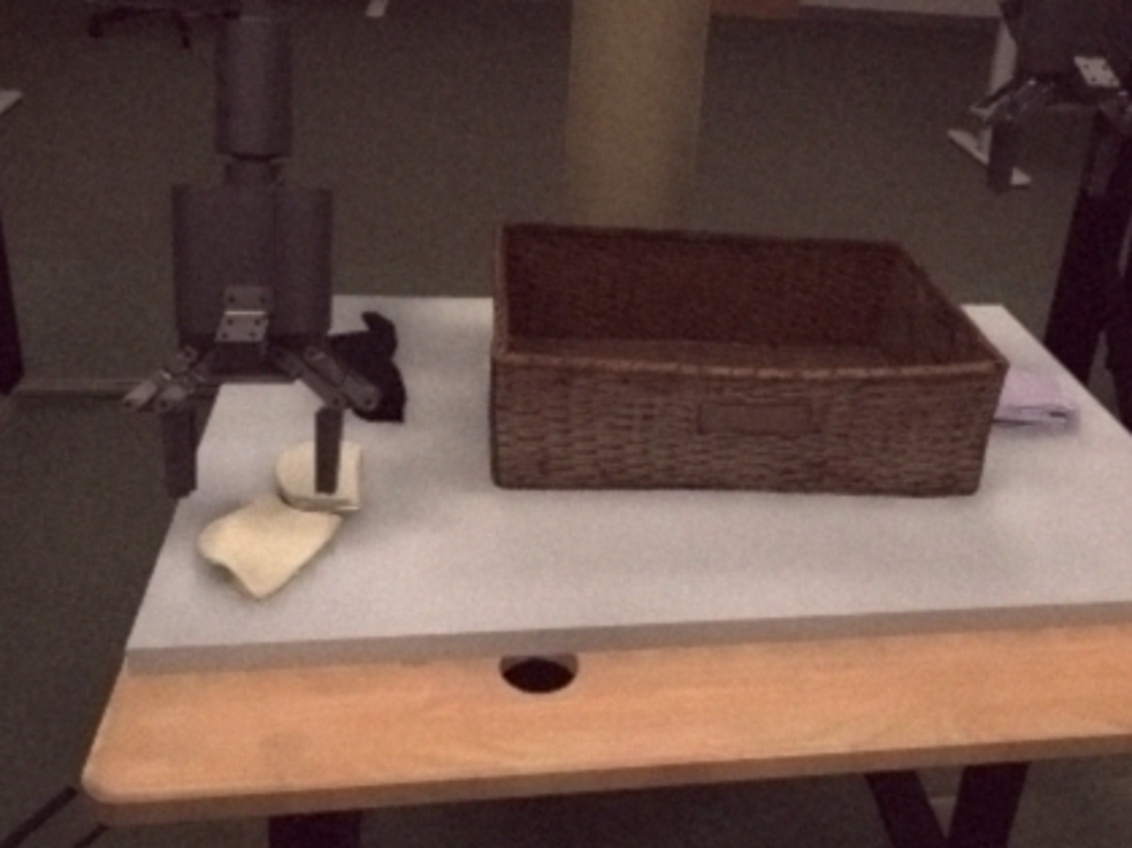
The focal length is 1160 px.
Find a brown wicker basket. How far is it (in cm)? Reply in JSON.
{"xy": [743, 331], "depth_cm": 111.9}
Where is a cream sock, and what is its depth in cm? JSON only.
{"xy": [269, 559], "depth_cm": 75.1}
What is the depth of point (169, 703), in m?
0.674
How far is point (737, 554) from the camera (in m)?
0.824
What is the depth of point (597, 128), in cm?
133.0
